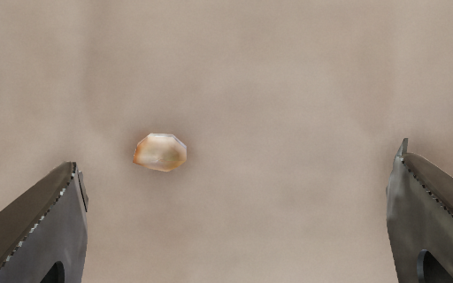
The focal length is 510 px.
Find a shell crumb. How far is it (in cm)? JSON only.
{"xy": [151, 151], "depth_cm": 10.7}
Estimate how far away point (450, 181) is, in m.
0.084
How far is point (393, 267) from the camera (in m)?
0.140
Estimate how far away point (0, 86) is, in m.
0.100
